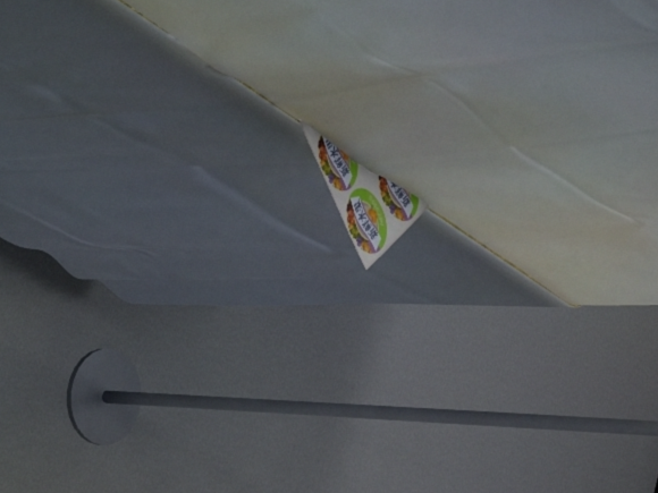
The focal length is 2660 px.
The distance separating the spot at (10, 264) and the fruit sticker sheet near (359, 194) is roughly 2.5 ft.
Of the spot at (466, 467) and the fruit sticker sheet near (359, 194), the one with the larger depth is the spot at (466, 467).
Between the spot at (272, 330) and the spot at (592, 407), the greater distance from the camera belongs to the spot at (592, 407).
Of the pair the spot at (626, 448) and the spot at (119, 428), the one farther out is the spot at (626, 448).
